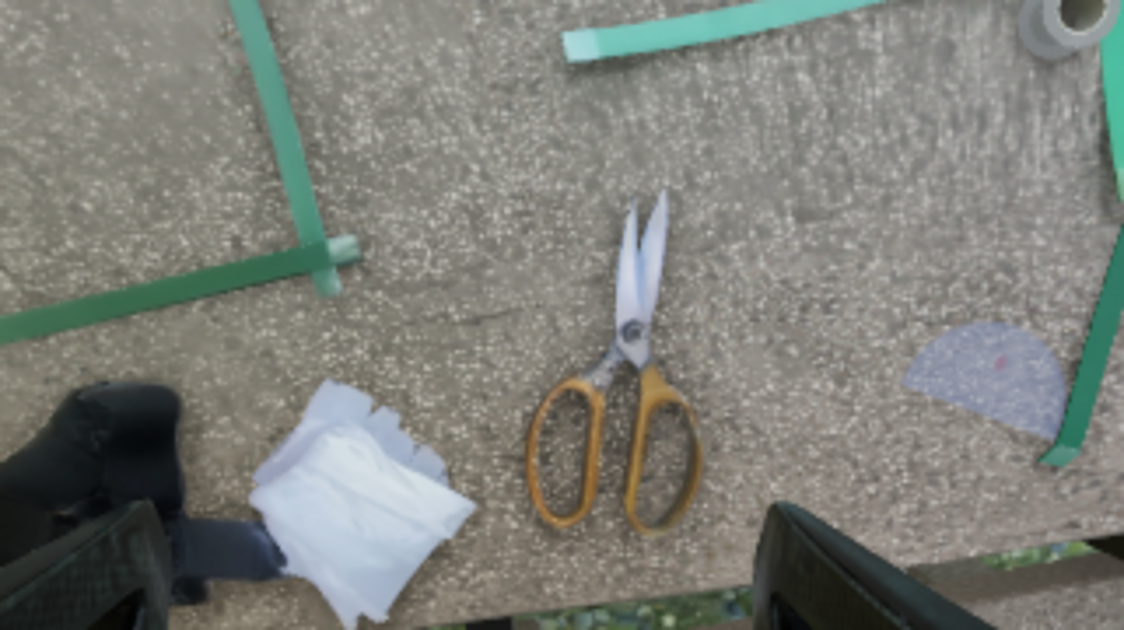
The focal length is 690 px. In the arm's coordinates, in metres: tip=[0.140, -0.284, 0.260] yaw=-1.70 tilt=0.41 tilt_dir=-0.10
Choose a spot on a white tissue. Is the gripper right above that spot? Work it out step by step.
White tissue: pixel (362, 509)
Spot straight below the gripper: (491, 342)
Error right in the picture: about -0.076 m
Error up in the picture: about -0.098 m
Picture right, in the arm's axes = (cos(yaw), sin(yaw)) = (cos(-1.70), sin(-1.70)) = (-0.129, -0.992)
Picture up, in the arm's axes = (-sin(yaw), cos(yaw)) = (0.992, -0.129)
Move = error right * picture right + error up * picture up = -0.076 * (-0.129, -0.992) + (-0.098) * (0.992, -0.129) = (-0.087, 0.088) m
Goal = tip + move = (0.140, -0.284) + (-0.087, 0.088) = (0.053, -0.196) m
Distance to move = sqrt((-0.087)^2 + 0.088^2) = 0.124 m
Lined up (within 0.02 m)? 0.124 >= 0.02, so no
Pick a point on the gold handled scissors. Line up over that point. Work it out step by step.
Gold handled scissors: pixel (649, 383)
Spot straight below the gripper: (491, 342)
Error right in the picture: about 0.093 m
Error up in the picture: about -0.022 m
Picture right, in the arm's axes = (cos(yaw), sin(yaw)) = (cos(-1.70), sin(-1.70)) = (-0.129, -0.992)
Picture up, in the arm's axes = (-sin(yaw), cos(yaw)) = (0.992, -0.129)
Move = error right * picture right + error up * picture up = 0.093 * (-0.129, -0.992) + (-0.022) * (0.992, -0.129) = (-0.034, -0.089) m
Goal = tip + move = (0.140, -0.284) + (-0.034, -0.089) = (0.106, -0.373) m
Distance to move = sqrt((-0.034)^2 + (-0.089)^2) = 0.095 m
Lined up before the move (within 0.02 m)? 0.095 >= 0.02, so no
